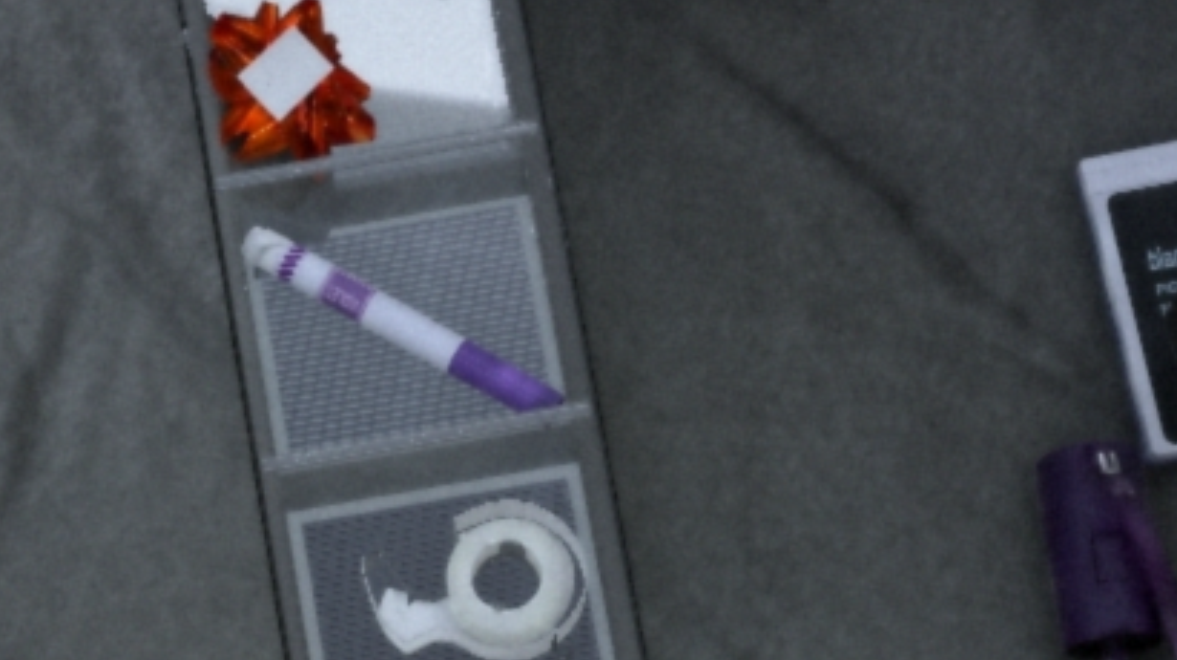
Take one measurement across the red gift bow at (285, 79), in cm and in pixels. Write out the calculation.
Physical span ≈ 5.3 cm
Opposite edges: (215, 91), (349, 69)
Apparent span = sqrt((349 - 215)^2 + (91 - 69)^2) = 136 px
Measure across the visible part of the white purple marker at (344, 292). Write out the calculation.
Physical span ≈ 9.2 cm
Opposite edges: (247, 238), (453, 354)
Apparent span = sqrt((453 - 247)^2 + (354 - 238)^2) = 236 px
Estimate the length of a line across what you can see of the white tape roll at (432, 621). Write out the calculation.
Physical span ≈ 8.2 cm
Opposite edges: (376, 618), (585, 560)
Apparent span = sqrt((585 - 376)^2 + (618 - 560)^2) = 217 px
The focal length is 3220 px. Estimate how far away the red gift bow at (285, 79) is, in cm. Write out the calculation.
Distance from the camera = focal length * physical span / apparent span = 3220 * 5.3 / 136 = 125.5 cm
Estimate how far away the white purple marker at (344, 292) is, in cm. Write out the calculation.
Distance from the camera = focal length * physical span / apparent span = 3220 * 9.2 / 236 = 125.5 cm
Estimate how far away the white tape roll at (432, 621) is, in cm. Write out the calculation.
Distance from the camera = focal length * physical span / apparent span = 3220 * 8.2 / 217 = 121.7 cm
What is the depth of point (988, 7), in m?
1.250
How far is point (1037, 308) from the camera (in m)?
1.226
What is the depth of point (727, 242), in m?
1.241
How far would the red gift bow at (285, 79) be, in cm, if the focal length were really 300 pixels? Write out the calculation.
Distance from the camera = focal length * physical span / apparent span = 300 * 5.3 / 136 = 11.7 cm
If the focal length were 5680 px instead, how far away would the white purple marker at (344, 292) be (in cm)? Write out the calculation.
Distance from the camera = focal length * physical span / apparent span = 5680 * 9.2 / 236 = 221.4 cm
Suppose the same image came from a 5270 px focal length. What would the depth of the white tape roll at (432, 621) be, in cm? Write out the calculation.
Distance from the camera = focal length * physical span / apparent span = 5270 * 8.2 / 217 = 199.1 cm
